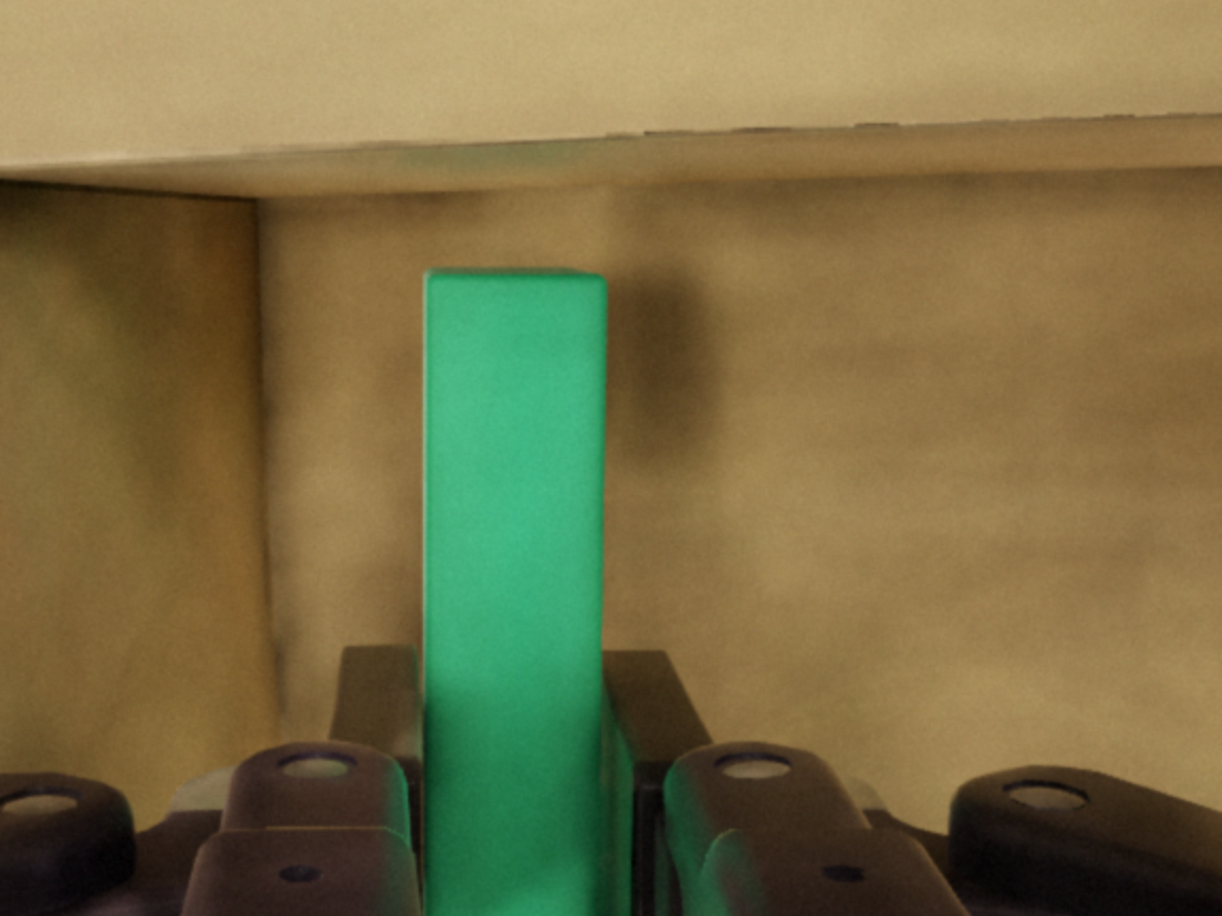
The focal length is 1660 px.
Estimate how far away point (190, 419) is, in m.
0.183
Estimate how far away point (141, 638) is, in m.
0.172
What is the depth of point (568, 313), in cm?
13.5
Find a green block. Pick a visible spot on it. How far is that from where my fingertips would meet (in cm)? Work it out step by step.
Where the fingertips would meet: pixel (504, 756), depth ≈ 16.0 cm
Green block: pixel (502, 611), depth ≈ 13.8 cm
Forward = object depth - fingertip depth = 13.8 - 16.0 = -2.2 cm
Right of the fingertips ≈ -0.1 cm
Down from the fingertips ≈ -1.6 cm
Straight-line distance = sqrt(forward^2 + right^2 + down^2) = sqrt((-2.2)^2 + (-0.1)^2 + (-1.6)^2) = 2.7 cm
